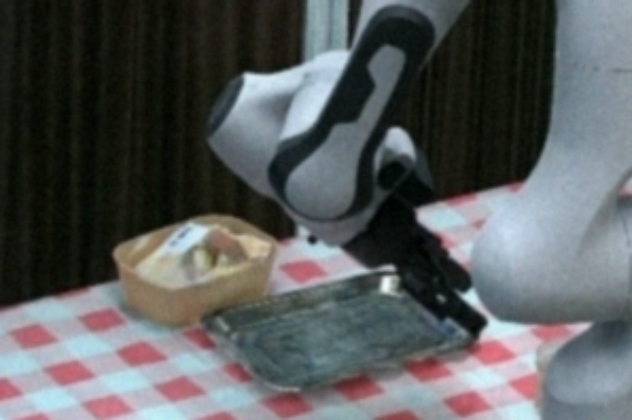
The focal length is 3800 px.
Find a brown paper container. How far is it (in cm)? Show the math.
Position in the image: (177, 312)
Opposite edges: (123, 295), (278, 243)
Span in the image = √((278 - 123)² + (295 - 243)²) = 163 px
Physical span ≈ 17.4 cm
Distance from the camera = focal length × physical span / span in the image = 3800 × 17.4 / 163 = 405.6 cm
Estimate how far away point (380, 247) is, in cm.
367.8
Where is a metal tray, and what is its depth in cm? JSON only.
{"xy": [353, 319], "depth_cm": 398.3}
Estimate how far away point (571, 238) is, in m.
3.31
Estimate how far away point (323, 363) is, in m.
3.89
